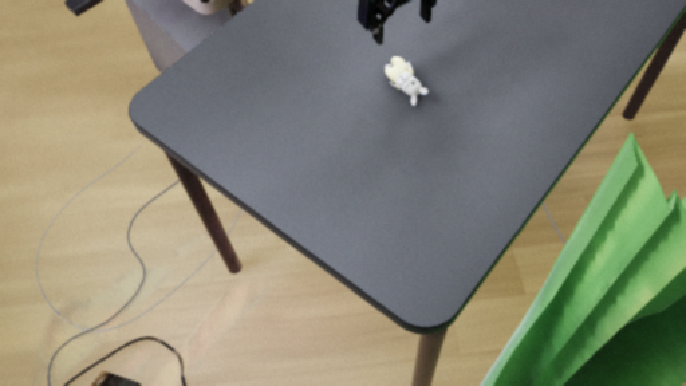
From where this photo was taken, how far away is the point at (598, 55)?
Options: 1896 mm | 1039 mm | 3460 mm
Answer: 1039 mm
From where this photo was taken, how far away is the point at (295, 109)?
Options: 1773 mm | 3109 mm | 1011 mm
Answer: 1011 mm
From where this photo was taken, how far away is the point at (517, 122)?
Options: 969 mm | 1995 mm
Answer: 969 mm
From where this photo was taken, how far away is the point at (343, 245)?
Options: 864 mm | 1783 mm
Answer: 864 mm
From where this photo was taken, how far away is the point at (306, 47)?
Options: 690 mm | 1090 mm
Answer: 1090 mm
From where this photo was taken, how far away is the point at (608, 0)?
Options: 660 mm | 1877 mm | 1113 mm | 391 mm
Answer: 1113 mm
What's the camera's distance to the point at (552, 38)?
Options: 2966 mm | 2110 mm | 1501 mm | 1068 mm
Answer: 1068 mm
